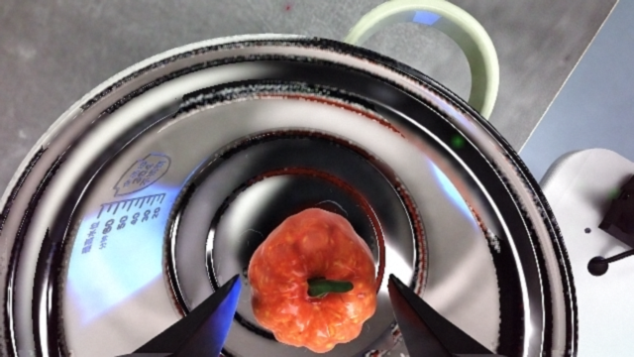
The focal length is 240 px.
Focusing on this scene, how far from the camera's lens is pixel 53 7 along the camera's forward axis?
214 millimetres

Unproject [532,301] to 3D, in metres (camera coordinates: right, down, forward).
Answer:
(0.089, 0.051, 0.099)

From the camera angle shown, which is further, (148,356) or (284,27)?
(284,27)

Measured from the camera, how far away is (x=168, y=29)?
215 mm

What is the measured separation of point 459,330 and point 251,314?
14.7 centimetres

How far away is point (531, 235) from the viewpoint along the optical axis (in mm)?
96

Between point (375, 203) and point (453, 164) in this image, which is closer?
point (453, 164)

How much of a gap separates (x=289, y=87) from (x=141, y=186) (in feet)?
0.331

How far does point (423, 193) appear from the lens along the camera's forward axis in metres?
0.147

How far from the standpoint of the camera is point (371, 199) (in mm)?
176

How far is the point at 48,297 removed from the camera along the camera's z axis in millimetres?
105

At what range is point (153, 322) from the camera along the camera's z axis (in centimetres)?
15.8

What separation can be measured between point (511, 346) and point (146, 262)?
0.678 feet

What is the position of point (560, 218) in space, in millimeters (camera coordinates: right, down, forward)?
(228, 38, 224)

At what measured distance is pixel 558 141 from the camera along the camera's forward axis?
37.72 inches

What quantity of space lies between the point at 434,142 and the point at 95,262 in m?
0.173

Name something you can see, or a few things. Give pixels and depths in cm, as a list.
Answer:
- orange pumpkin (314, 266): 12.3 cm

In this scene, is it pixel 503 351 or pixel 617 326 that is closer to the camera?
pixel 503 351
